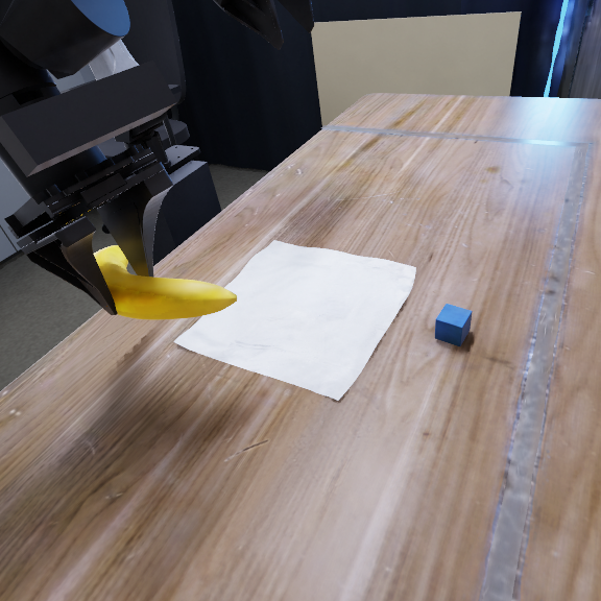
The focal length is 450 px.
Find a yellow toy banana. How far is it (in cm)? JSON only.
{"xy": [144, 306], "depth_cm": 35.8}
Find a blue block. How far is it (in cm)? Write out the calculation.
Position in the image: (459, 320)
Endpoints: (446, 342), (458, 306)
Apparent size = sqrt((458 - 446)^2 + (342 - 306)^2) = 38 px
True size ≈ 3.5 cm
Distance from the camera = focal length * true size / apparent size = 450 * 3.5 / 38 = 41.4 cm
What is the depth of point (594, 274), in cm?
47.9
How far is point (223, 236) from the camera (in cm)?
63.6
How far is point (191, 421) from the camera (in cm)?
40.1
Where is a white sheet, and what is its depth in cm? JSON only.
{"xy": [334, 312], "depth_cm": 48.3}
